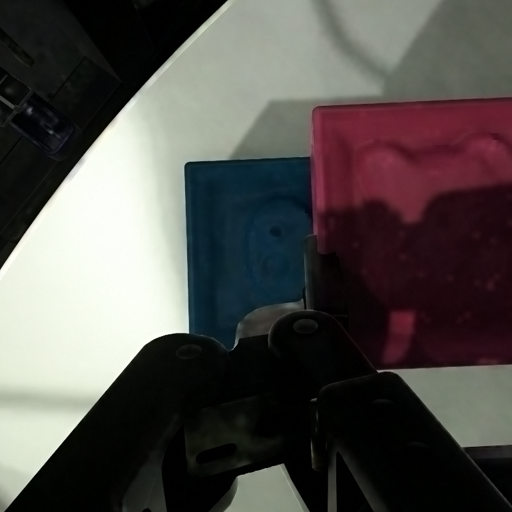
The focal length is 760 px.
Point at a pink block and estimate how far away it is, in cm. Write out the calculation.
Pixel: (485, 202)
Opposite edges: (445, 100), (457, 366)
Size in pixels = sqrt((457 - 445)^2 + (366 - 100)^2) = 266 px
Physical size ≈ 5.3 cm
Depth = focal length * physical size / size in pixels = 760 * 5.3 / 266 = 15.1 cm
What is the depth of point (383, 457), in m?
0.09
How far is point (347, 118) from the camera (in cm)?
15.6
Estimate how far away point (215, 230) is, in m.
0.22
